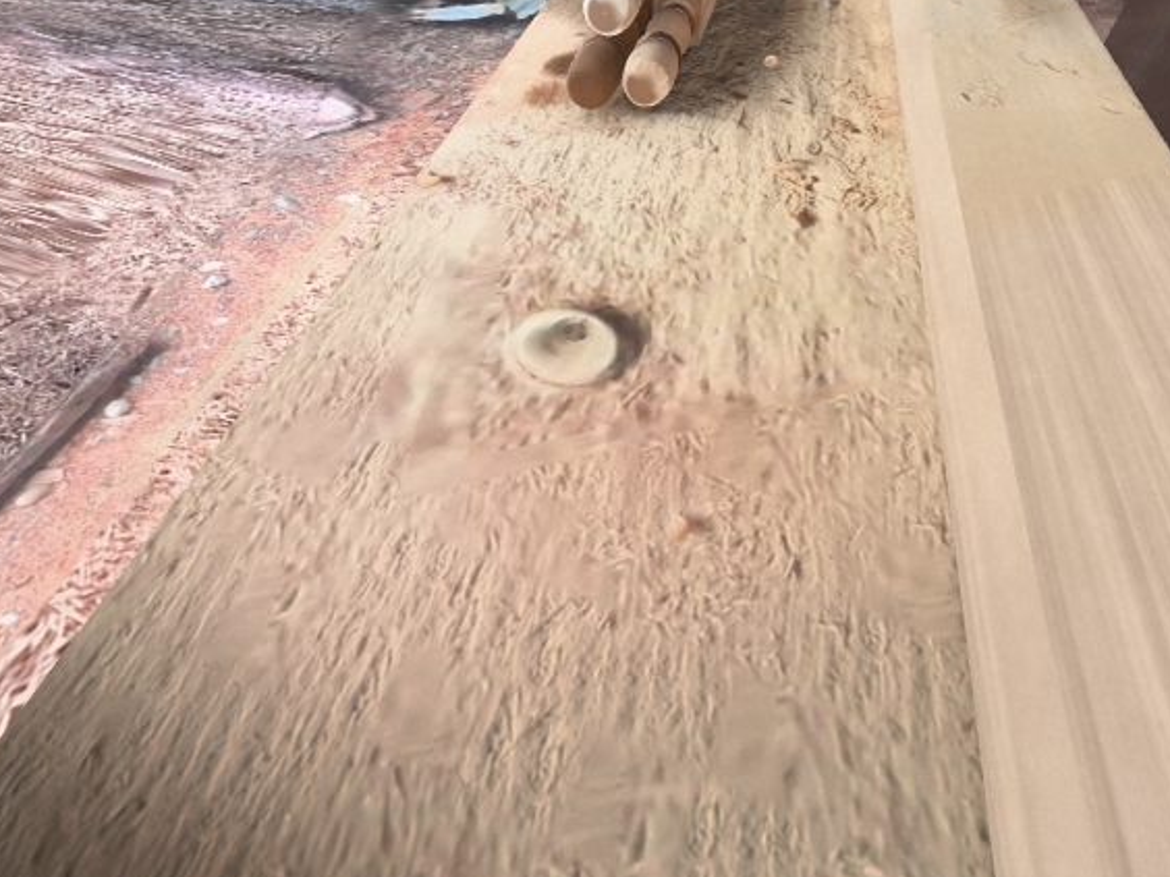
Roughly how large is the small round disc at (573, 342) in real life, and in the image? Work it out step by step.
Physical span ≈ 10.4 cm
Opposite edges: (514, 342), (638, 342)
Span in pixels = 638 - 514 = 124 px
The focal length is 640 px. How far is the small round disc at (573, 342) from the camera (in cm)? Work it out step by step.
Depth = focal length * physical span / span in pixels = 640 * 10.4 / 124 = 53.7 cm
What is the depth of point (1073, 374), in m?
0.383
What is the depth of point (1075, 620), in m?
0.290
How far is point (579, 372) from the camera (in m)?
0.509
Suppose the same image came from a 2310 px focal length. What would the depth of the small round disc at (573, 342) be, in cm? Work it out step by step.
Depth = focal length * physical span / span in pixels = 2310 * 10.4 / 124 = 193.7 cm
